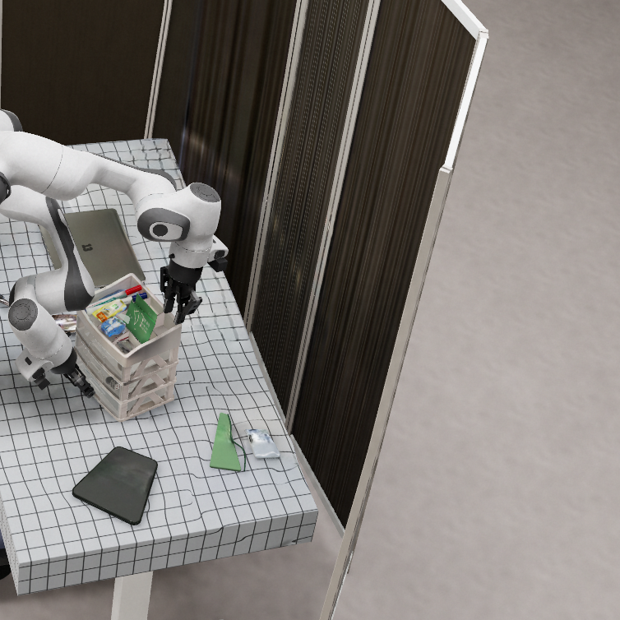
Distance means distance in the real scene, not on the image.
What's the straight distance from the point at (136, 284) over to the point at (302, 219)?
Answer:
78 centimeters.
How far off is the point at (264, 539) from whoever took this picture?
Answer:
346 centimeters.
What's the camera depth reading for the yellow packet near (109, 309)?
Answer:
352 centimeters.
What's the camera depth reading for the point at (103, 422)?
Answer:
356 centimeters.
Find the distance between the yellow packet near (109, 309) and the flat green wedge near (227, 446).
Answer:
42 centimeters.
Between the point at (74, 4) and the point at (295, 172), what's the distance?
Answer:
83 centimeters.
